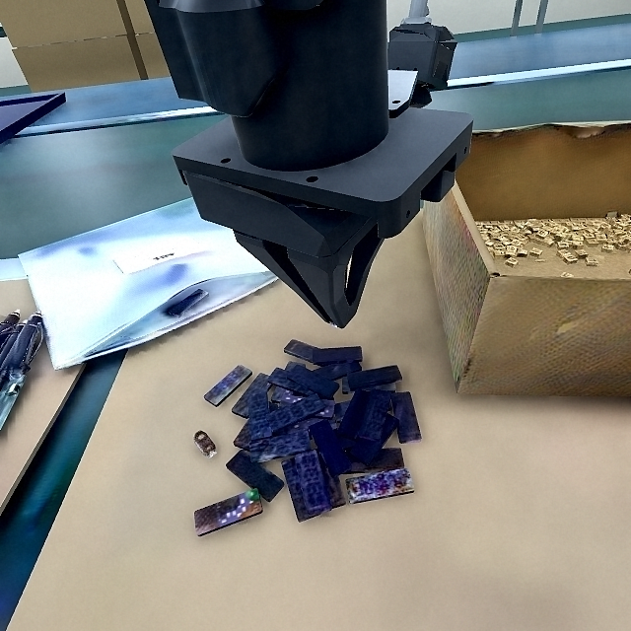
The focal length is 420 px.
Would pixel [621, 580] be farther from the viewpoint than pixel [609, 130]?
no
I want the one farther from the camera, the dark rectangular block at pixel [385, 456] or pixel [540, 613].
dark rectangular block at pixel [385, 456]
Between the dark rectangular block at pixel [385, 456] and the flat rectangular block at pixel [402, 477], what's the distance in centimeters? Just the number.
1.2
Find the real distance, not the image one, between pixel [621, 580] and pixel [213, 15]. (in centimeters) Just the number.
21.8
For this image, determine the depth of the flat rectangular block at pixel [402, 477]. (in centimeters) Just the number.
17.8
